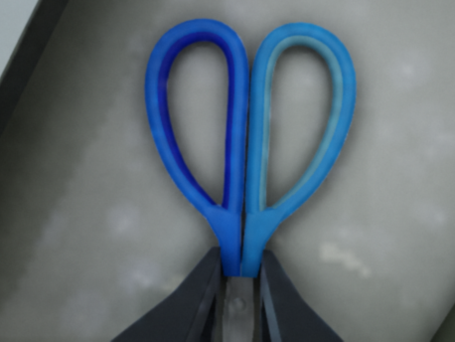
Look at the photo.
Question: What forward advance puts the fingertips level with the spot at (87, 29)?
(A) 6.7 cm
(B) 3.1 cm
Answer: B

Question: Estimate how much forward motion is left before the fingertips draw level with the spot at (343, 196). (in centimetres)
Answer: 1.1 cm

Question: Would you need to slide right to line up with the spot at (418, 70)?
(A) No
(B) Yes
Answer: B

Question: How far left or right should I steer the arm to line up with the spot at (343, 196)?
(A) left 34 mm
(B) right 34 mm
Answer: B

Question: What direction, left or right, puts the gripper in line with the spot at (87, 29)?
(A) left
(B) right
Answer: A

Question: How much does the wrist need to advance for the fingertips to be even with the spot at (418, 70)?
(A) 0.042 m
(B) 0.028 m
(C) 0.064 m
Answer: B

